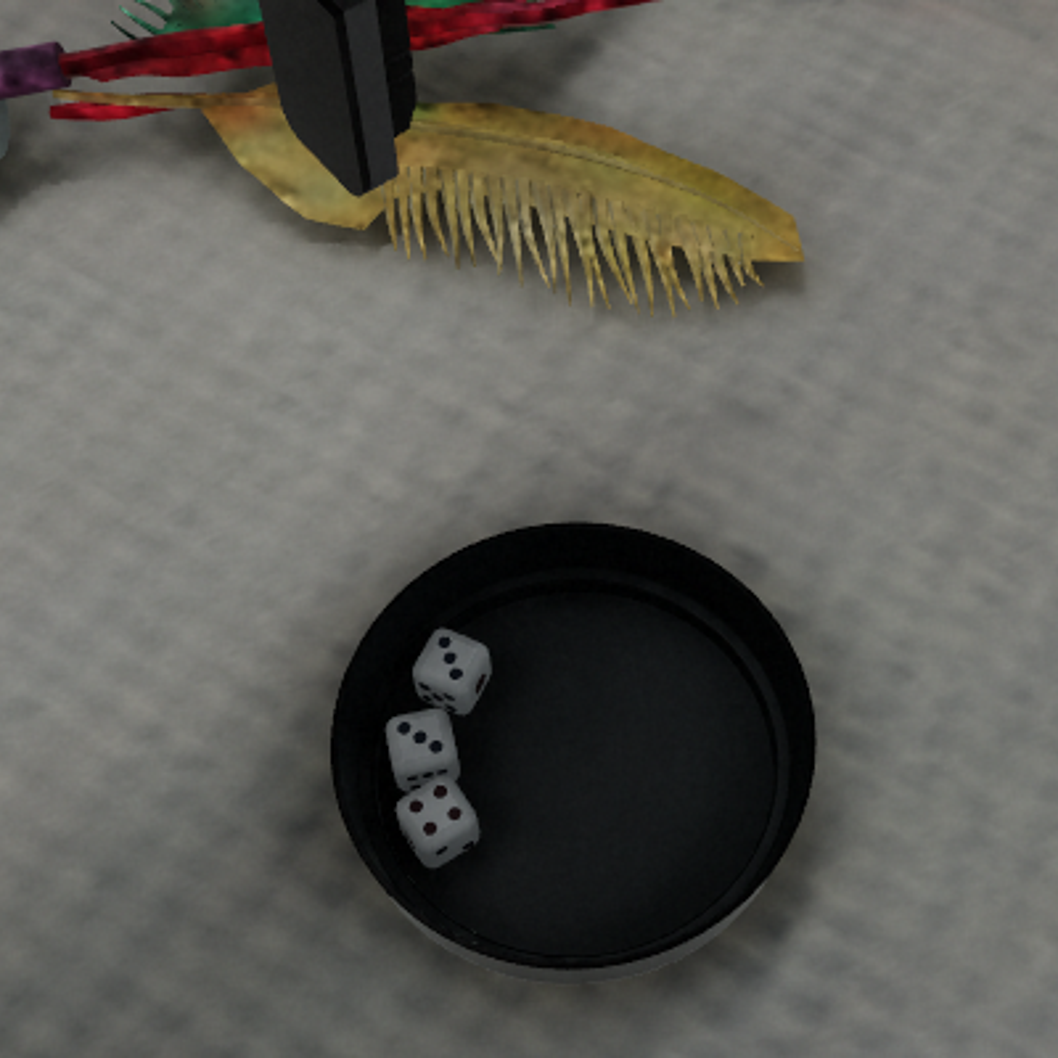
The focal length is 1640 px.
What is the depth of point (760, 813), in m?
0.290
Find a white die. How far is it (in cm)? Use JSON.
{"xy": [456, 686], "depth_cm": 28.7}
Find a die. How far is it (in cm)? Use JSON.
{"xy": [435, 839], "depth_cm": 27.3}
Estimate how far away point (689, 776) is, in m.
0.293
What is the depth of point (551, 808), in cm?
28.8
